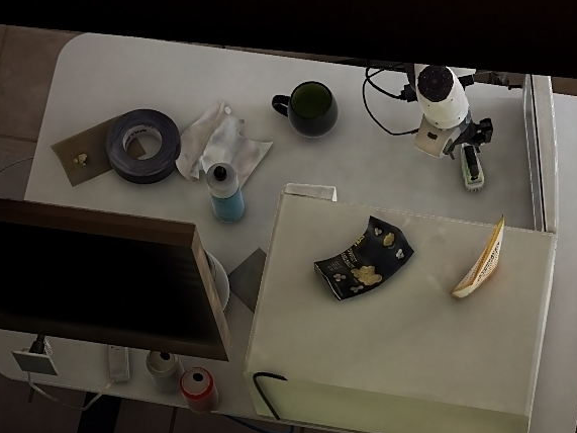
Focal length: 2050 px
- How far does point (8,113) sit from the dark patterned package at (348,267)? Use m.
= 1.67
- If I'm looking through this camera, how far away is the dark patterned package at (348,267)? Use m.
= 3.80
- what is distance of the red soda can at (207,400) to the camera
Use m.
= 4.02
